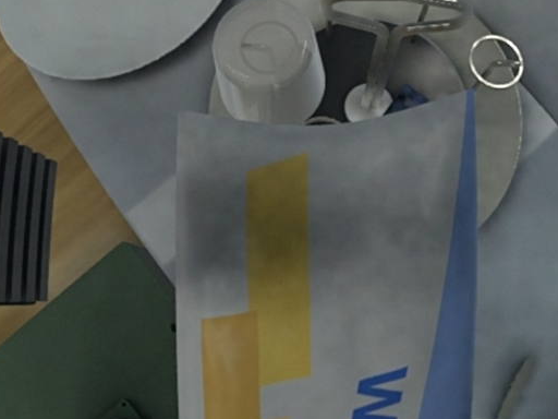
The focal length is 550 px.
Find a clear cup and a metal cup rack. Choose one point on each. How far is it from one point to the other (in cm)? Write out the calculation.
Clear cup: pixel (258, 62), depth ≈ 34.1 cm
Metal cup rack: pixel (368, 87), depth ≈ 41.4 cm
Difference in the image plane ≈ 7.6 cm
Depth difference = 41.4 - 34.1 = 7.3 cm
Total distance = √(difference in the image plane² + depth difference²) = √(7.6² + 7.3²) = 10.5 cm
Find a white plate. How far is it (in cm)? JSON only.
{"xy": [80, 10], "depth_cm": 51.4}
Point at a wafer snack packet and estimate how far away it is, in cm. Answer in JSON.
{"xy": [359, 396], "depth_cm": 9.7}
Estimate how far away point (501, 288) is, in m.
0.462
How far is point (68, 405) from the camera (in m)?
0.700
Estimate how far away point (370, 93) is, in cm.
42.5
